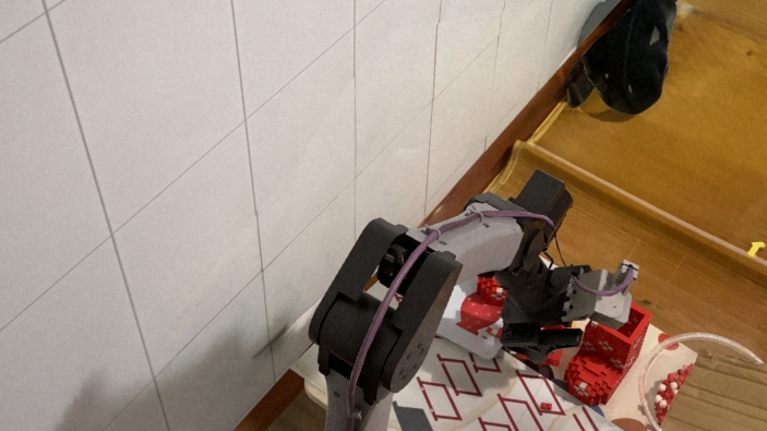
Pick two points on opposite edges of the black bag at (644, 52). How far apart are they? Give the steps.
Physical size ~ 15.4 cm
Edges: (615, 23), (667, 74)
Size in pixels = sqrt((667 - 615)**2 + (74 - 23)**2) = 73 px
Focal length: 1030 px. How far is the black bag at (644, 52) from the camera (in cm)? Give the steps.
Depth = focal length * physical size / size in pixels = 1030 * 15.4 / 73 = 217.3 cm
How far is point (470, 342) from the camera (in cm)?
134.2
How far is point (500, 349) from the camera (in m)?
1.342
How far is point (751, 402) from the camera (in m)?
1.243
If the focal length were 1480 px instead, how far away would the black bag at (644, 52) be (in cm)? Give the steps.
Depth = focal length * physical size / size in pixels = 1480 * 15.4 / 73 = 312.2 cm
